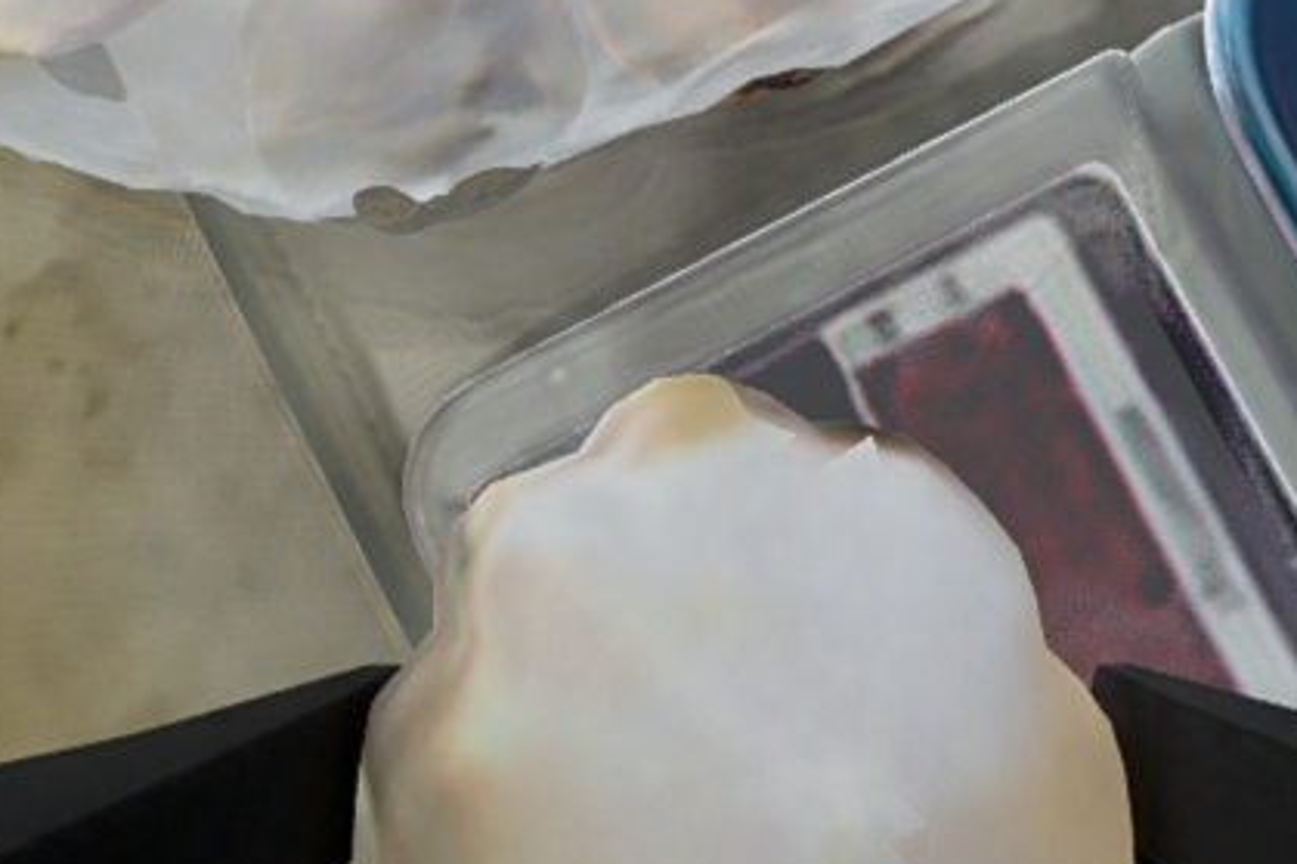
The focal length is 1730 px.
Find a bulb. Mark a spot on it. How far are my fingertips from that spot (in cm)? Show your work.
Where the fingertips would meet: pixel (749, 753), depth ~ 11.8 cm
Bulb: pixel (679, 850), depth ~ 8.8 cm
Ahead = object depth - fingertip depth = 8.8 - 11.8 = -3.0 cm
Right of the fingertips ~ -0.4 cm
Down from the fingertips ~ -0.4 cm
Total distance = sqrt(ahead**2 + right**2 + down**2) = sqrt((-3.0)**2 + (-0.4)**2 + (-0.4)**2) = 3.1 cm
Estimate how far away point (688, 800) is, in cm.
8.8
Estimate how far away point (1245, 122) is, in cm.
18.3
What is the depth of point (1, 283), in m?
0.236
